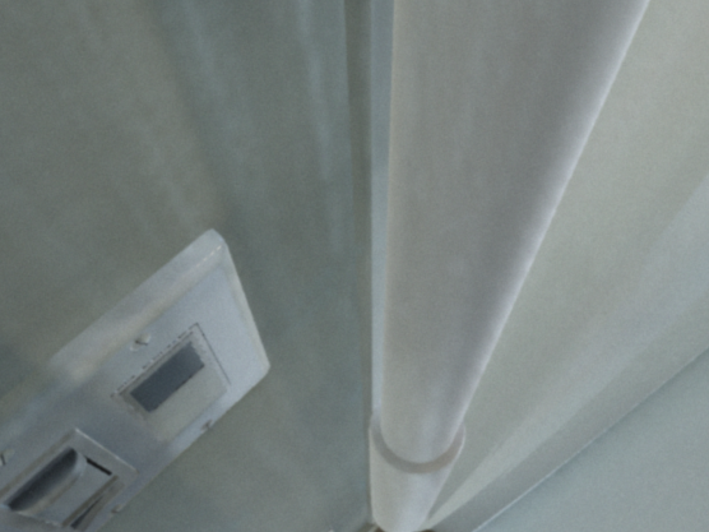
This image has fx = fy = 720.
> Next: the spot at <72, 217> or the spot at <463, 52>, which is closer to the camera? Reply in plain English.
That would be the spot at <463, 52>.
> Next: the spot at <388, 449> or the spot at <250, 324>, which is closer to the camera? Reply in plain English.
That would be the spot at <388, 449>.
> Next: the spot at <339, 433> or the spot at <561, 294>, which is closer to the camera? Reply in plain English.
That would be the spot at <561, 294>.
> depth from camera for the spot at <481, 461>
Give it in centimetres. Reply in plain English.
The depth is 57.5 centimetres.
